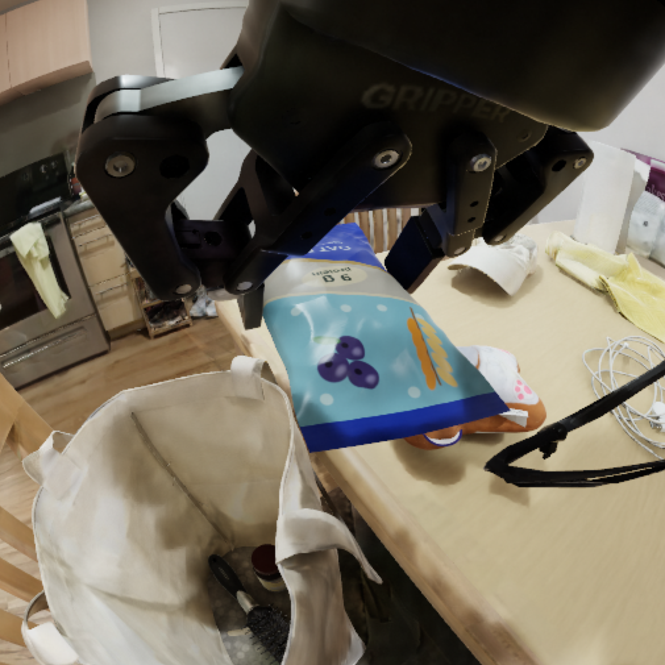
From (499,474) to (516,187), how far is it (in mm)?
97

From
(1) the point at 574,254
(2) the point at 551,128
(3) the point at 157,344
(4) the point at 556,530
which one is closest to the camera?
(2) the point at 551,128

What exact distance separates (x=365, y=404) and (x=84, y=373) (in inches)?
79.56

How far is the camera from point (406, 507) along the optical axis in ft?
0.73

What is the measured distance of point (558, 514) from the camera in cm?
20.2

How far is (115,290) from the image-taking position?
169.5 cm

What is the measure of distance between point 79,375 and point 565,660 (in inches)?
83.16

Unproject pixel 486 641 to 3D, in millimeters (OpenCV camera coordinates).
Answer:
(98, 180, 136)

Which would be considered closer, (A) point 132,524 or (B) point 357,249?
(B) point 357,249

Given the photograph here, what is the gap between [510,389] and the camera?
0.24 m

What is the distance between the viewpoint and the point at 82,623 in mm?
134

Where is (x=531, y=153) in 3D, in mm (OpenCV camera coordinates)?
(63, -58, 90)

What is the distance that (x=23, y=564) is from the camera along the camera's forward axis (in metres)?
0.67

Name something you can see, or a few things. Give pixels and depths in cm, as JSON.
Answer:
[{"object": "black hair brush", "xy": [267, 620], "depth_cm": 34.0}, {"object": "white charging cable", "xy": [664, 427], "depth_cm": 24.7}, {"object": "white bag", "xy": [145, 478], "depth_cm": 33.2}, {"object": "blue snack packet", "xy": [362, 382], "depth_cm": 10.7}, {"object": "yellow cloth", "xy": [619, 282], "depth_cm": 55.6}]

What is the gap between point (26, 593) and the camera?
142mm

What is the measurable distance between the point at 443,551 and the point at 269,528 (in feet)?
1.11

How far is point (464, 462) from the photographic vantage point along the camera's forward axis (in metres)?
0.25

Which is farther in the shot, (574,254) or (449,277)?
(574,254)
